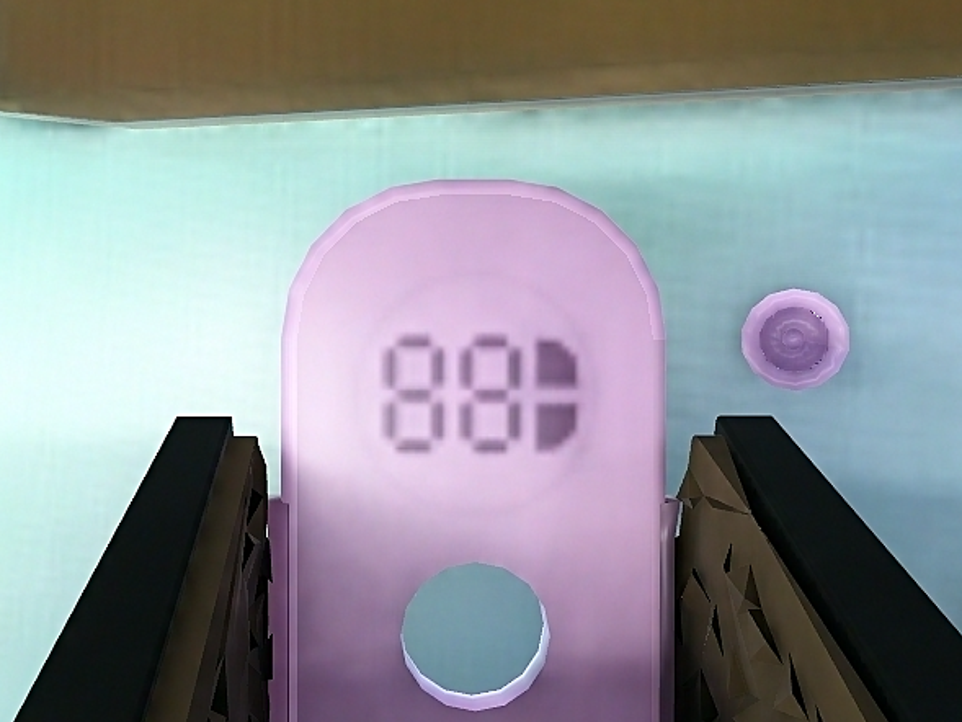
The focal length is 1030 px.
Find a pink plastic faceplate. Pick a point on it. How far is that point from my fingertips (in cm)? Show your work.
Where the fingertips would meet: pixel (470, 570), depth ≈ 8.0 cm
Pink plastic faceplate: pixel (423, 322), depth ≈ 7.3 cm
Ahead = object depth − fingertip depth = 7.3 − 8.0 = -0.7 cm
Right of the fingertips ≈ -0.4 cm
Down from the fingertips ≈ -1.9 cm
Distance = √(ahead² + right² + down²) = √((-0.7)² + (-0.4)² + (-1.9)²) = 2.1 cm
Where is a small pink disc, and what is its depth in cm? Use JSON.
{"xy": [789, 320], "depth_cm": 12.0}
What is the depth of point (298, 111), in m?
0.131
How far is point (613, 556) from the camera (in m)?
0.074
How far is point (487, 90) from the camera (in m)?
0.124
